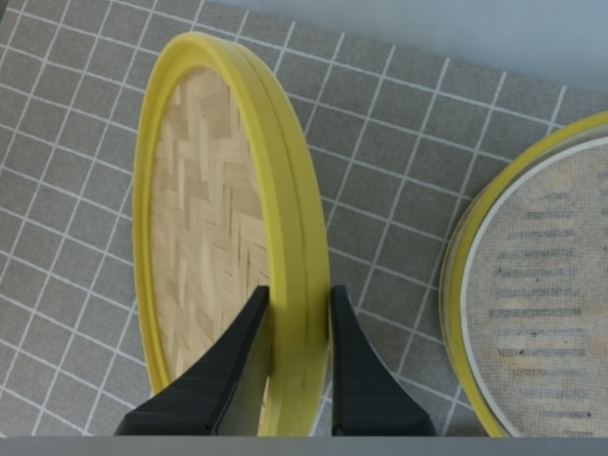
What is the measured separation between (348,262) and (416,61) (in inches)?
7.33

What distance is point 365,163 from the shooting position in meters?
0.341

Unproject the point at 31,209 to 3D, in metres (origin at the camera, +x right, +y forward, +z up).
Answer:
(-0.272, 0.421, 0.019)

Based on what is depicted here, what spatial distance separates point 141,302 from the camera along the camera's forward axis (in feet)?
1.157

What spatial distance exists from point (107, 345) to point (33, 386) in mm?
86

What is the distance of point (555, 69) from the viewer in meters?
0.295

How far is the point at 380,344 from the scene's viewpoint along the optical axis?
32.3 cm

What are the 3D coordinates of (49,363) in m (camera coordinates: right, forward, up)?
(-0.241, 0.397, -0.130)

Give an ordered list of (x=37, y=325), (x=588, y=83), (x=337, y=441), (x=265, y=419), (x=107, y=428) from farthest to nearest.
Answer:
1. (x=37, y=325)
2. (x=107, y=428)
3. (x=588, y=83)
4. (x=265, y=419)
5. (x=337, y=441)

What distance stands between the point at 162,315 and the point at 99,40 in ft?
0.959

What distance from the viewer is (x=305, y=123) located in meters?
0.359

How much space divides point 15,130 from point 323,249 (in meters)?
0.432

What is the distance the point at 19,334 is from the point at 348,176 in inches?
14.04

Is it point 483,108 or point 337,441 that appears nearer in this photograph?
point 337,441

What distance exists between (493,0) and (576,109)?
0.122 metres

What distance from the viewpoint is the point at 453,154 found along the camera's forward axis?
12.73 inches

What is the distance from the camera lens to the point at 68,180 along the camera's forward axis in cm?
41.3

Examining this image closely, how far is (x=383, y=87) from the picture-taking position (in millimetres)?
344

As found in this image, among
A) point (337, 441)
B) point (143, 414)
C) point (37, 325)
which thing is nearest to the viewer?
point (337, 441)

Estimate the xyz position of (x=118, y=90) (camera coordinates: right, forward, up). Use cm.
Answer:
(-18.3, 41.0, 13.7)

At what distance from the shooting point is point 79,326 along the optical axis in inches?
15.50

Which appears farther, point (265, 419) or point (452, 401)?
point (452, 401)

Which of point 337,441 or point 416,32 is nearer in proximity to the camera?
point 337,441
